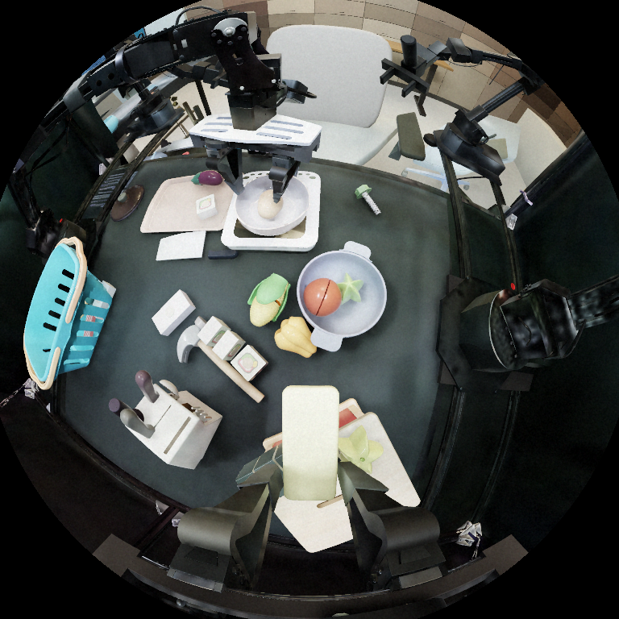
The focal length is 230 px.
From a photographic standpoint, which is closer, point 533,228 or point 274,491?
point 274,491

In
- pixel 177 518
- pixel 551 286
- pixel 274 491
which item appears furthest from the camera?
pixel 177 518

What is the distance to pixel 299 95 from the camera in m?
0.186

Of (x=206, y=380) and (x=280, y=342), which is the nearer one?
(x=280, y=342)

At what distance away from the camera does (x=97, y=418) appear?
28.2 cm

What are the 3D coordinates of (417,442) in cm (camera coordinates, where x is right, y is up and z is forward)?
(17.4, -21.4, 29.0)

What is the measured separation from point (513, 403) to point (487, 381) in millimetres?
109

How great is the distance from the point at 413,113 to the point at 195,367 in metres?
1.131

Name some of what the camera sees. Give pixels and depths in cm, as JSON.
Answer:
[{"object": "teal basket", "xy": [74, 326], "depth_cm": 23.6}, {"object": "flat white slab", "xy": [168, 245], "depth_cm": 36.0}]

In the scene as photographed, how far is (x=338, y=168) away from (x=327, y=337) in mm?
357

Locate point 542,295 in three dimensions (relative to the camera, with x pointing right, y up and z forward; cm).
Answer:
(28.0, 1.7, 16.8)

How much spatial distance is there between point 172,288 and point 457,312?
0.485 m

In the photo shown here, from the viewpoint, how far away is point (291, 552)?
22.6 centimetres

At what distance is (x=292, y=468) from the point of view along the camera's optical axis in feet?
0.360

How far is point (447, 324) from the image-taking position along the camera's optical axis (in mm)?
312

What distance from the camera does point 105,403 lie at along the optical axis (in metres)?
0.291

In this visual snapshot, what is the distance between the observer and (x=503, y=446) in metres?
0.264

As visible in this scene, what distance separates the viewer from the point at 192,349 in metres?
0.322
